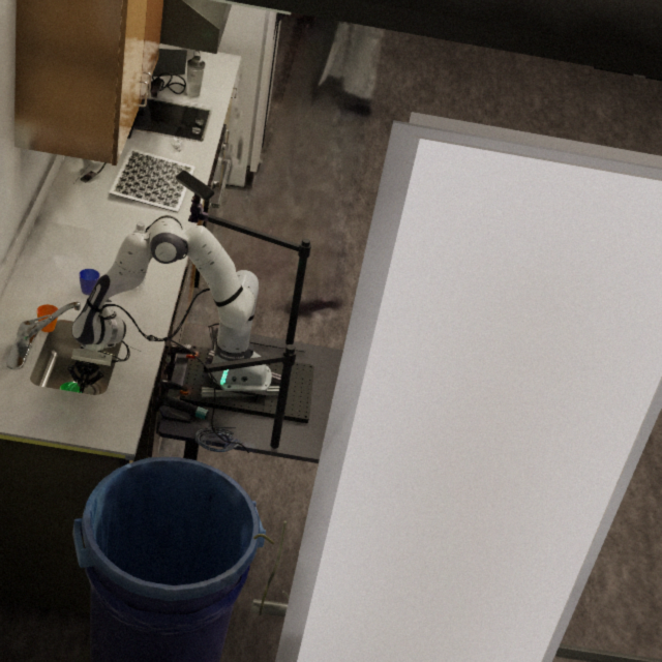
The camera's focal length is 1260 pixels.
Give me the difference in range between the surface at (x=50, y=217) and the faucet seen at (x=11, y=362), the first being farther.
roughly 74 cm
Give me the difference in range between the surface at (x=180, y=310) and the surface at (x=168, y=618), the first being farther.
roughly 123 cm
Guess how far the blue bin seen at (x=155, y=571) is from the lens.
roughly 441 cm
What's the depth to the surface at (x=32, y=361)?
roughly 441 cm
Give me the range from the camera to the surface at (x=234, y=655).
roughly 464 cm
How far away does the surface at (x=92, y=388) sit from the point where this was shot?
roughly 459 cm
